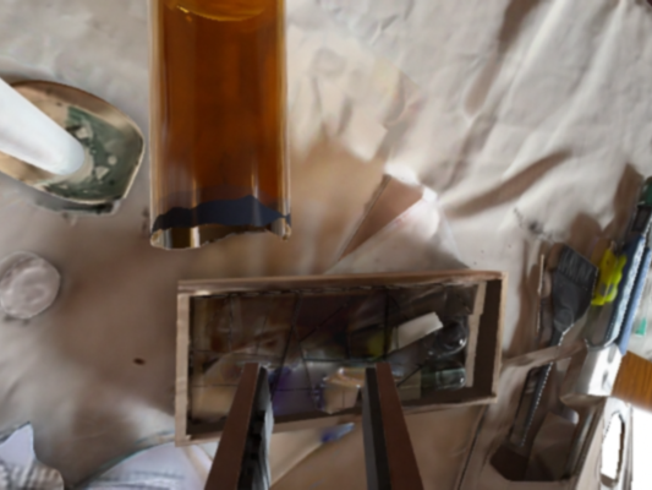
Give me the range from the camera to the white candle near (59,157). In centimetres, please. 19.2 cm
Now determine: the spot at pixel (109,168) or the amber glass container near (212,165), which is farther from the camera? the spot at pixel (109,168)
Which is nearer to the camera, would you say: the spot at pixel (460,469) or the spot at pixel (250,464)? the spot at pixel (250,464)
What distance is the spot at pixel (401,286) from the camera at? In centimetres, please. 27.5 cm
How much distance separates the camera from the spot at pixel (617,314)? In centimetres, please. 35.7 cm
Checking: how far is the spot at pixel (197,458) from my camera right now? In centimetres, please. 23.3 cm
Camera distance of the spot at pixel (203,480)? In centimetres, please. 23.5 cm
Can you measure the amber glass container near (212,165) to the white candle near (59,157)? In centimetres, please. 7.7 cm
